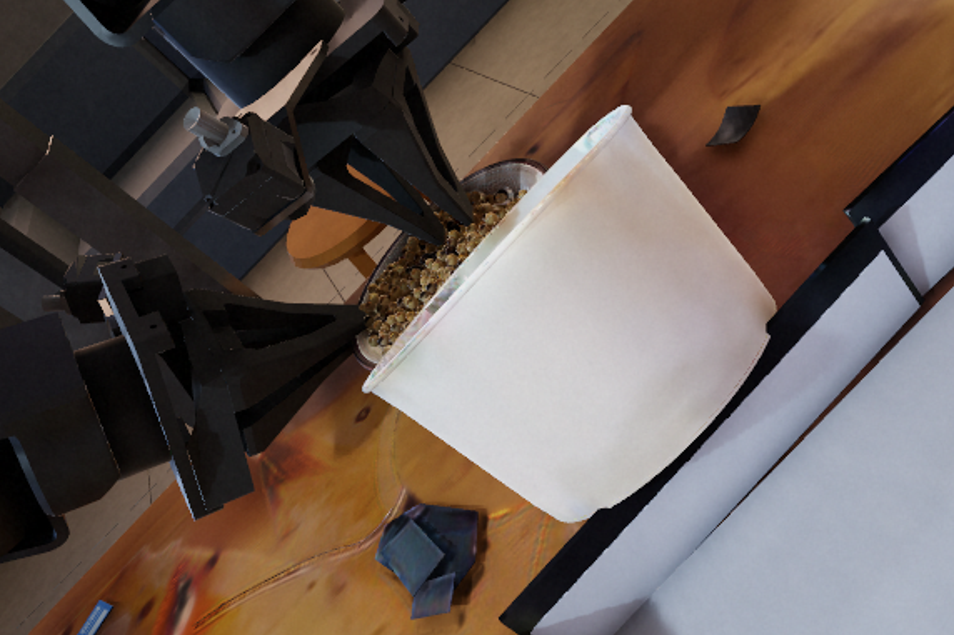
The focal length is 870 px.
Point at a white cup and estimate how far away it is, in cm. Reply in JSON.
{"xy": [596, 345], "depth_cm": 22.8}
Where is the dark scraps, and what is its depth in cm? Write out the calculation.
Pixel: (414, 544)
Endpoints: (395, 571), (430, 538)
Size in pixels = √((430 − 395)² + (571 − 538)²) = 48 px
Real size ≈ 1.9 cm
Distance from the camera = focal length × real size / size in pixels = 870 × 1.9 / 48 = 34.4 cm
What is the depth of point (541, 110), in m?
0.515
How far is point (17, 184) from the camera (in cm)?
76.5
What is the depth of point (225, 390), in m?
0.347
